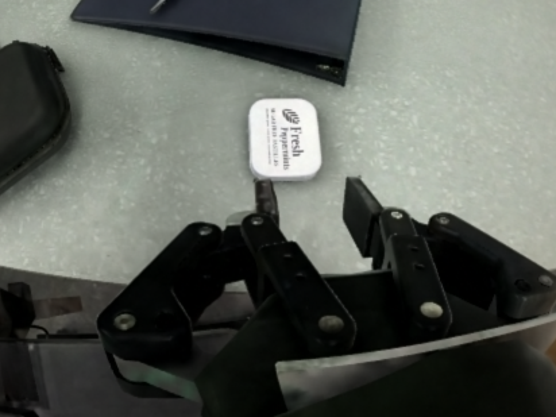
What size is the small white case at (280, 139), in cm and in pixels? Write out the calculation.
Real size ≈ 4.9 cm
Edge pixels: (249, 139), (319, 139)
Apparent size = 319 - 249 = 70 px
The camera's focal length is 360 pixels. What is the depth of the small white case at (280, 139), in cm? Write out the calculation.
Distance = focal length * real size / apparent size = 360 * 4.9 / 70 = 25.2 cm
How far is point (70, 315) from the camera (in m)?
0.910
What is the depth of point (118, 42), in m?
0.293
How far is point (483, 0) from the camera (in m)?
0.316
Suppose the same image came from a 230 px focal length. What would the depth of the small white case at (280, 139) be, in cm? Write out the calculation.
Distance = focal length * real size / apparent size = 230 * 4.9 / 70 = 16.1 cm
